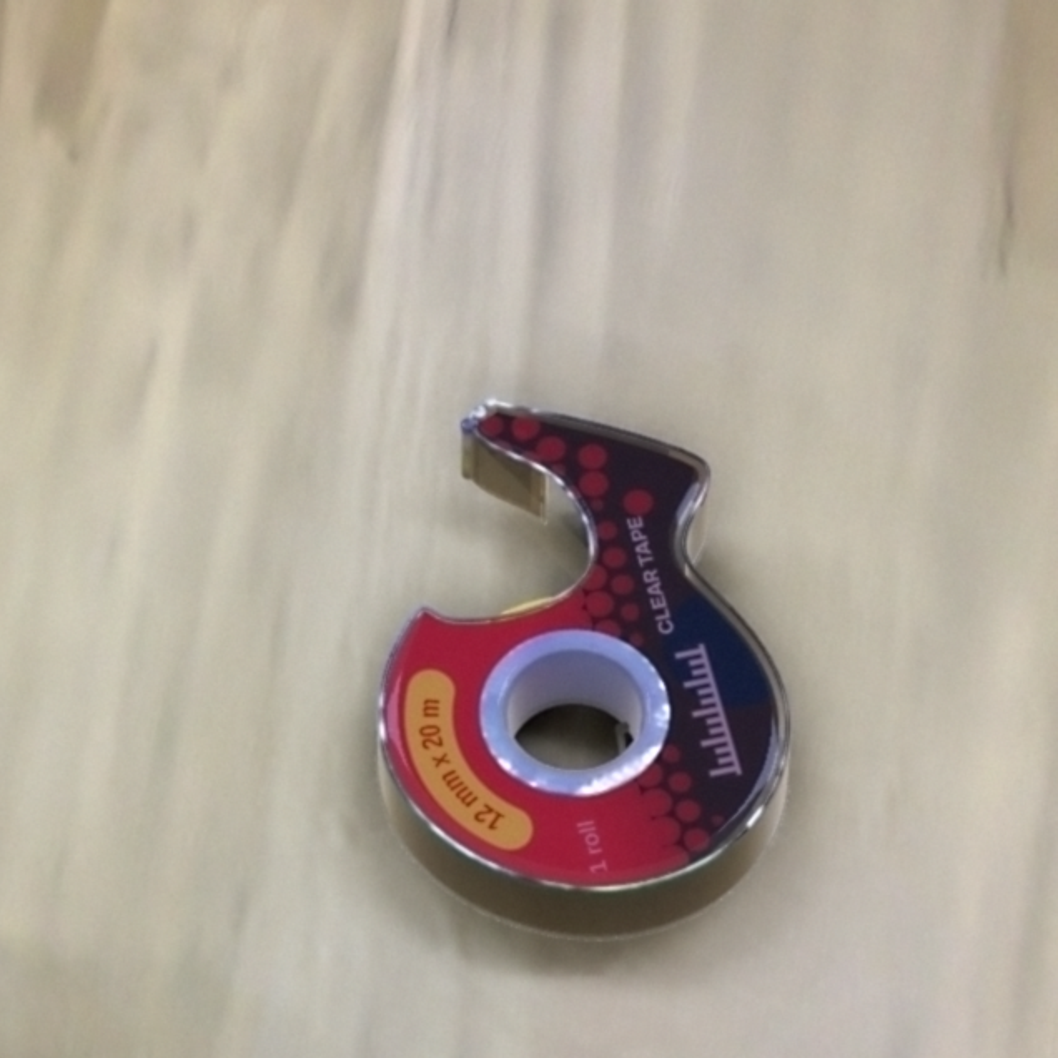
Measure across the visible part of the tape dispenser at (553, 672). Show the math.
Physical span ≈ 6.3 cm
Edges: (404, 626), (789, 746)
Span in pixels = √((789 - 404)² + (746 - 626)²) = 403 px
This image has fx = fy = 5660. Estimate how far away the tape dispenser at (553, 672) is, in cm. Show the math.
Distance from the camera = focal length · physical span / span in pixels = 5660 · 6.3 / 403 = 88.5 cm
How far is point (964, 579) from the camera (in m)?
0.908
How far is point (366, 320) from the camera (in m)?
0.936
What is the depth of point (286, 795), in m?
0.895
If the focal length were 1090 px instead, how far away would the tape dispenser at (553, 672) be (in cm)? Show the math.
Distance from the camera = focal length · physical span / span in pixels = 1090 · 6.3 / 403 = 17.0 cm
